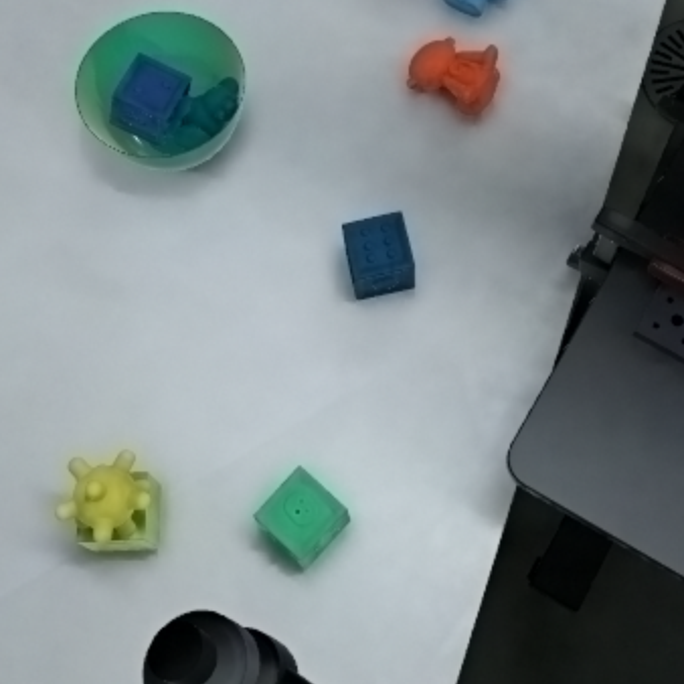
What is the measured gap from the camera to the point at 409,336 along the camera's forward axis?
1064mm

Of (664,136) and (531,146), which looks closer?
(531,146)

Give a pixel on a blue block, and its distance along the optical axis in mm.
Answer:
[146,102], 1074 mm

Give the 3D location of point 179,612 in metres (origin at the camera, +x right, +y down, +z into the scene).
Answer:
(-0.131, 0.219, 1.006)

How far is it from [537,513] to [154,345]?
74.9cm

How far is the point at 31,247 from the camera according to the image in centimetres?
111.2

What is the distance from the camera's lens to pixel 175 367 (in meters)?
1.069

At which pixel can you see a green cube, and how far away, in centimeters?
(298, 515), 96.8 centimeters

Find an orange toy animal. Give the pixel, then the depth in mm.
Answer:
(476,69), 1096 mm

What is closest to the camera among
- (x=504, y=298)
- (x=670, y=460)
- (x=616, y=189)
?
(x=670, y=460)

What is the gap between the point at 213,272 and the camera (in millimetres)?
1094

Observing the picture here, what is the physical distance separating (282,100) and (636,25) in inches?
14.23

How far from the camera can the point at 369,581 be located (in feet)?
3.291

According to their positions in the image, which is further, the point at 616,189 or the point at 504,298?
the point at 616,189

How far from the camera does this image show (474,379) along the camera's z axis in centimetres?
104.9

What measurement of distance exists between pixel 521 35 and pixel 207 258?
1.247 ft

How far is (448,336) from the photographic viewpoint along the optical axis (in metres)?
1.062

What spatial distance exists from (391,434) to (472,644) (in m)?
0.654

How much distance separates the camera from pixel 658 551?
2.930 feet

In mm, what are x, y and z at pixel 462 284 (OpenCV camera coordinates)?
(110, -53, 1076)
